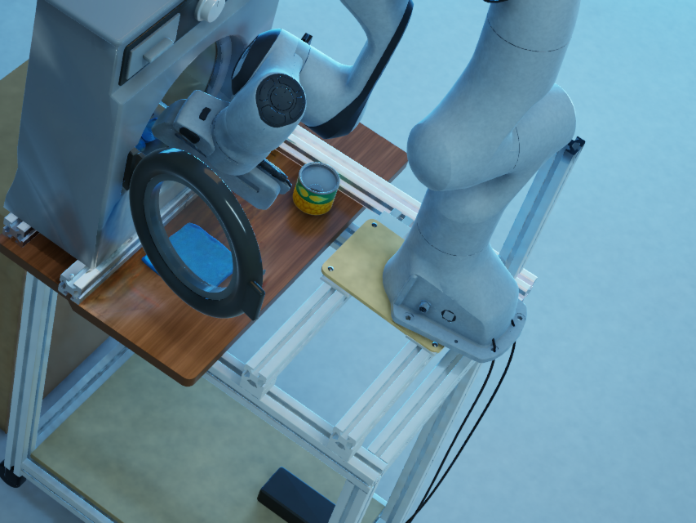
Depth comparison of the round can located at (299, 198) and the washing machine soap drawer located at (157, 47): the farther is the round can.
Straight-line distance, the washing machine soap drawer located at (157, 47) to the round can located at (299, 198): 0.51 meters.
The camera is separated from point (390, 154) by 2.69 meters.
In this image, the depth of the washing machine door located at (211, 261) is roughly 2.21 meters.
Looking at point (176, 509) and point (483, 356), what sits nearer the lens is point (483, 356).
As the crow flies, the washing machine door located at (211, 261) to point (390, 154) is 0.57 meters.
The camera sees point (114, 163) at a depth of 2.19 meters.
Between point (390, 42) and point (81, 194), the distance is 0.48 meters.
